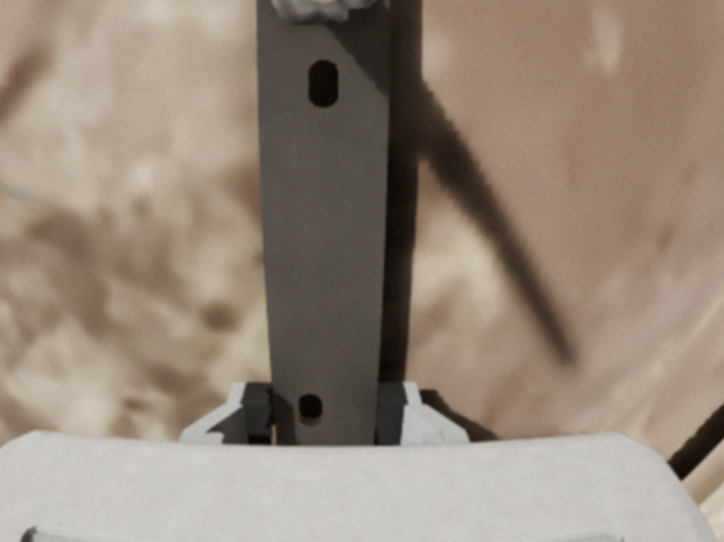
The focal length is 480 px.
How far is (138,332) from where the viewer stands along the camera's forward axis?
182 mm

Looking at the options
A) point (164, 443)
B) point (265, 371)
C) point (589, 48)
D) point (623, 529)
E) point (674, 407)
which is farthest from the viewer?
point (674, 407)

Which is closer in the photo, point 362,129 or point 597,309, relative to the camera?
point 362,129

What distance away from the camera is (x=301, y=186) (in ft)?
0.47

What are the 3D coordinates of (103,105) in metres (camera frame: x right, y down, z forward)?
(-0.091, -0.062, 0.149)

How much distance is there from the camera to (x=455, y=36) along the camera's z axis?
0.15m

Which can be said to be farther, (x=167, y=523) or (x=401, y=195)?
(x=401, y=195)

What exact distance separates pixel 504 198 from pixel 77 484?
16.7 centimetres

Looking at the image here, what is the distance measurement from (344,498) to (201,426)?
0.190ft

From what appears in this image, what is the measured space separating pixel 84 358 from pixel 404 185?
0.15 meters

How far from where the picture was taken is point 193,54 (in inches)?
5.78

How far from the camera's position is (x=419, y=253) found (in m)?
0.18

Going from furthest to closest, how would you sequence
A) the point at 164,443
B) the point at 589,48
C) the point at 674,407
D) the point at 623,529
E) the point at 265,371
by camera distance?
the point at 674,407
the point at 265,371
the point at 589,48
the point at 164,443
the point at 623,529

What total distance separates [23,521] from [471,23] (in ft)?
0.66

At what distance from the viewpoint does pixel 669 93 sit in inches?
6.31

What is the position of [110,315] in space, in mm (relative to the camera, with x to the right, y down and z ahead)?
(-103, 17, 178)

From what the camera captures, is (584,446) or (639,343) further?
(639,343)

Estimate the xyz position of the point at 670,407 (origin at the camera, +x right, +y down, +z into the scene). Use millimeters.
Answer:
(169, 70, 216)

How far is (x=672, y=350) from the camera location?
0.20 meters

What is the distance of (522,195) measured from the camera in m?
0.17

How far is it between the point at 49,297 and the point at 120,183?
6.2cm

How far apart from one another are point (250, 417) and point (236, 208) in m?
0.07

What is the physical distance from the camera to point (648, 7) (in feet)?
0.49
